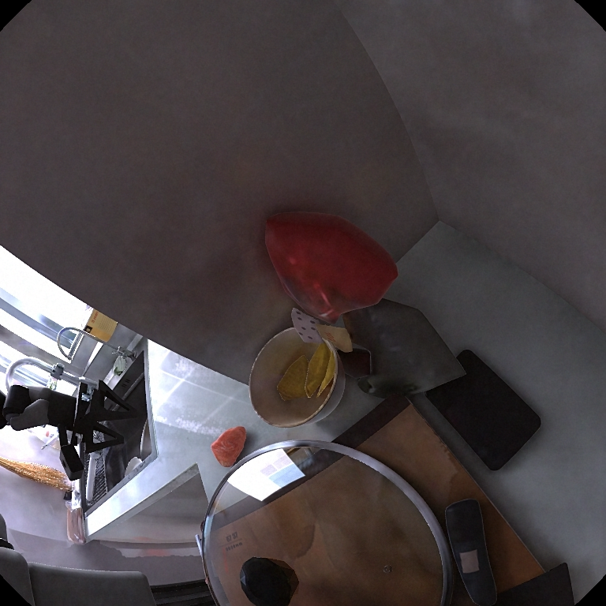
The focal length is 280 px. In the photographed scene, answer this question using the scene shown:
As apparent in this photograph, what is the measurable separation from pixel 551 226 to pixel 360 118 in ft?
0.758

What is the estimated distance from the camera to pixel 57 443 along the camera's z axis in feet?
2.522

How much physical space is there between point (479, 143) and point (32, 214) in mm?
433

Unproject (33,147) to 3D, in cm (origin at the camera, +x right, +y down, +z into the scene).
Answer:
(-23.5, -13.5, 13.5)

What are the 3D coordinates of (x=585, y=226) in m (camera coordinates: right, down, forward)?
(0.248, -0.067, 0.150)

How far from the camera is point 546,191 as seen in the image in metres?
0.171

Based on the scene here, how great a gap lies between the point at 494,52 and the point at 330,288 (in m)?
0.244

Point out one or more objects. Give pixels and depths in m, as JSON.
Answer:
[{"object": "white bowl", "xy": [293, 373], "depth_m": 0.361}, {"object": "red plastic bag", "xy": [321, 265], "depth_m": 0.231}, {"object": "spotted pale lilac packet", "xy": [309, 331], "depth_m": 0.341}, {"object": "chrome kitchen tap spout", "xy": [34, 360], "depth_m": 0.609}, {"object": "black rectangular slab", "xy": [496, 434], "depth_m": 0.216}]

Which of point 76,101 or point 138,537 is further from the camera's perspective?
point 138,537

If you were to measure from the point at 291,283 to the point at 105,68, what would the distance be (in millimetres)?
280

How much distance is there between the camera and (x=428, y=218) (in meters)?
0.390

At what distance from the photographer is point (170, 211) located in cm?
23.6

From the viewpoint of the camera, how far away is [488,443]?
21.6cm

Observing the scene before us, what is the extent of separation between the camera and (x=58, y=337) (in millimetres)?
566

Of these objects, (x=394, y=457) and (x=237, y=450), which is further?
(x=237, y=450)

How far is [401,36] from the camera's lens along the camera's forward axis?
160 millimetres

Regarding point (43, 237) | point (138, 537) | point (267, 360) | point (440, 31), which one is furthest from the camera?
point (138, 537)

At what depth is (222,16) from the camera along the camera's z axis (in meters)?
0.144
